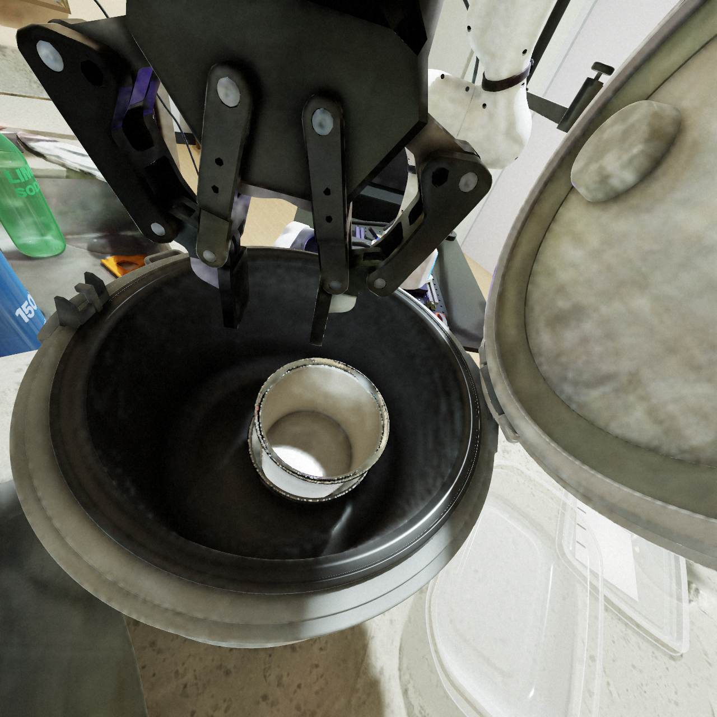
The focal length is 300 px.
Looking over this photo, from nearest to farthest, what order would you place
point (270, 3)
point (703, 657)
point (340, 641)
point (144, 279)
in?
point (270, 3) < point (144, 279) < point (340, 641) < point (703, 657)

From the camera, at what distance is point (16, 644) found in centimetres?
21.8

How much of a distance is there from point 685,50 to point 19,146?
1.061 metres

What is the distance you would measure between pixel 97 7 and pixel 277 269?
116.0 centimetres

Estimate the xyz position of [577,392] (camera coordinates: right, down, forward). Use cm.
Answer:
(11.4, 1.8, 15.6)

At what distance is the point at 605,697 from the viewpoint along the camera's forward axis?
28.9 cm

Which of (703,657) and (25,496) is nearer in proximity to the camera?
(25,496)

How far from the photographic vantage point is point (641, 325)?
13.6 cm

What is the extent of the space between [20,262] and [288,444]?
0.796 meters

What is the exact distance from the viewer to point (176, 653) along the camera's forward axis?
0.237m

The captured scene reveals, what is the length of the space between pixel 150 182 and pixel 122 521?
5.06 inches

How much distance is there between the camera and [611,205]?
6.63 inches

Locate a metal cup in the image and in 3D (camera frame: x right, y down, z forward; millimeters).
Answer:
[340,419], at (-19, 63, 309)

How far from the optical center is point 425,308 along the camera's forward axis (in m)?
0.267

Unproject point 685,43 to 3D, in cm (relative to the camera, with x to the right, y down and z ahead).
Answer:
(16.5, -15.8, 15.0)

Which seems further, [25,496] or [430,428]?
[430,428]

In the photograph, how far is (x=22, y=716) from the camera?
0.654 feet

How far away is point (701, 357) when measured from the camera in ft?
0.373
